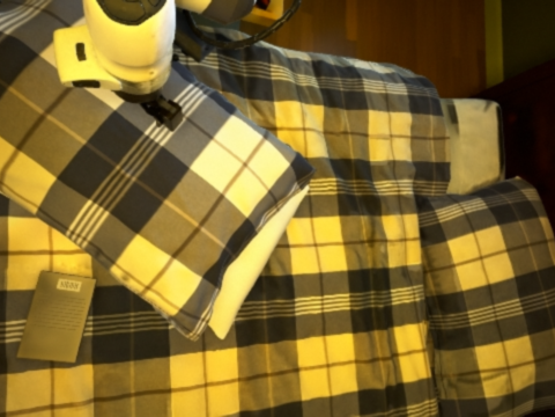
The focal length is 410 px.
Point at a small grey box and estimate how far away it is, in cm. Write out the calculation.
Position in the image: (61, 317)
Endpoints: (46, 360), (68, 274)
Size in pixels = √((68 − 46)² + (360 − 274)²) = 89 px
Real size ≈ 17.1 cm
Distance = focal length × real size / size in pixels = 410 × 17.1 / 89 = 78.8 cm
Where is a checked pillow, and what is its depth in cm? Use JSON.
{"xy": [494, 351], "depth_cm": 113.5}
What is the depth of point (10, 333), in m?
0.817
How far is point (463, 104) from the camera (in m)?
1.365
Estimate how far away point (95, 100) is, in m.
0.701
